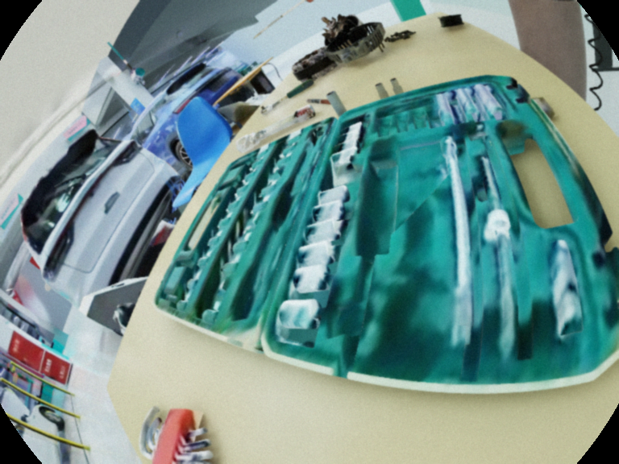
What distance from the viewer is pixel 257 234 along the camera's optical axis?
0.204m

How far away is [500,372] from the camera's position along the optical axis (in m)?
0.061

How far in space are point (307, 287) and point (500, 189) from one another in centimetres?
12.9

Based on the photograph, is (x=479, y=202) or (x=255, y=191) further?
(x=255, y=191)

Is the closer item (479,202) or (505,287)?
(505,287)

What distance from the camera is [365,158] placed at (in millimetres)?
184

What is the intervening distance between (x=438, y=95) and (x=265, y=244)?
0.673 feet

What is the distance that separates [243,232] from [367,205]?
0.448 ft

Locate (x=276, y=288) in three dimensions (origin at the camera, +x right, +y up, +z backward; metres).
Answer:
(-0.021, -0.036, -0.151)

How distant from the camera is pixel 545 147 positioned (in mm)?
96

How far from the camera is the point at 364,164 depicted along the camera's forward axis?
0.179 m

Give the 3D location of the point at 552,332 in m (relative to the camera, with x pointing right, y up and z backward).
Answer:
(0.095, -0.039, -0.055)

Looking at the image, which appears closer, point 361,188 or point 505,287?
point 505,287

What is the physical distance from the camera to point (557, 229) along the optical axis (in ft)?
0.239

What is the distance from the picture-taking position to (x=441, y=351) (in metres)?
0.081

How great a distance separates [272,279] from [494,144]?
17.5 cm

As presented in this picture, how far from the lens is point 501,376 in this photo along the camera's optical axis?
6.0 centimetres
